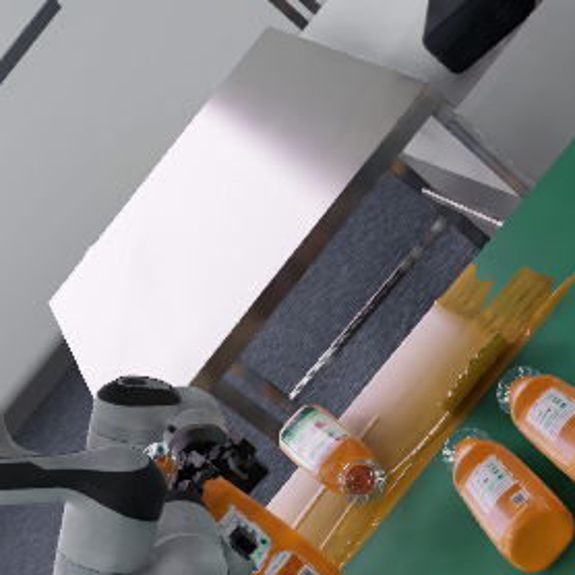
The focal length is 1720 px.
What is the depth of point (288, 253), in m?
2.920
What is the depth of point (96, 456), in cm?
172.9
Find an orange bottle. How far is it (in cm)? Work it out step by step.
Location: (485, 474)
Edge pixels: (482, 527), (535, 473)
Size in pixels = sqrt((535 - 482)^2 + (527 - 473)^2) = 76 px
Physical size: about 8.5 cm
Distance from the camera = focal length * physical size / size in pixels = 1720 * 8.5 / 76 = 192.4 cm
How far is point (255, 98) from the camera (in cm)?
367.2
